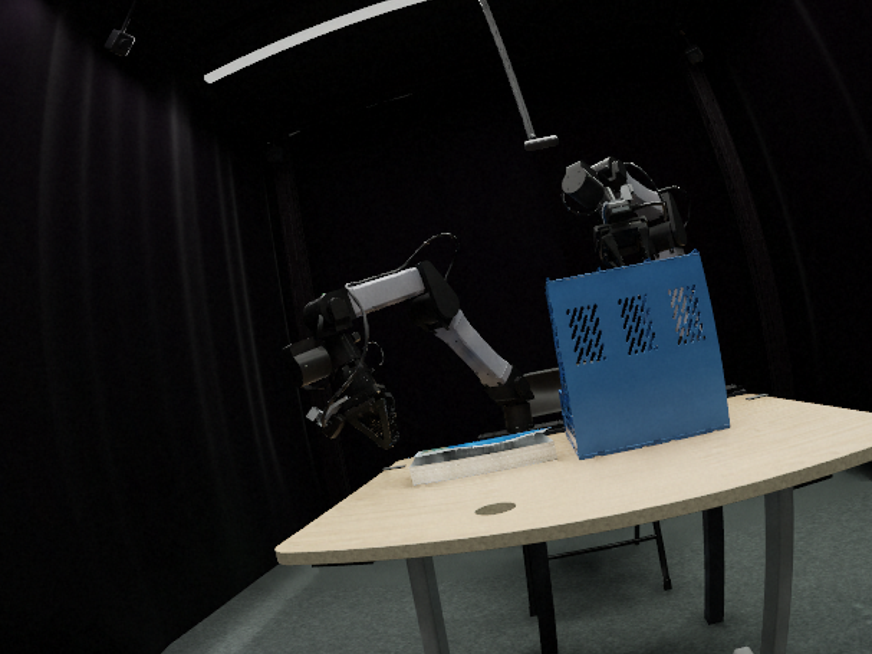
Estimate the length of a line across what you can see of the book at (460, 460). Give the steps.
True span ≈ 23.4 cm
Edge pixels: (409, 470), (554, 443)
Span in the image = sqrt((554 - 409)^2 + (470 - 443)^2) = 147 px
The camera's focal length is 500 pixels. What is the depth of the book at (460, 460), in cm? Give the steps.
Distance = focal length * true span / span in the image = 500 * 23.4 / 147 = 79.6 cm
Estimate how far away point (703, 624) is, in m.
0.99
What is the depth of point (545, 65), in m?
2.09
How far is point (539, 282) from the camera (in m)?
2.16
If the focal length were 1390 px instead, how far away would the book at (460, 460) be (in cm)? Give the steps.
Distance = focal length * true span / span in the image = 1390 * 23.4 / 147 = 221.3 cm
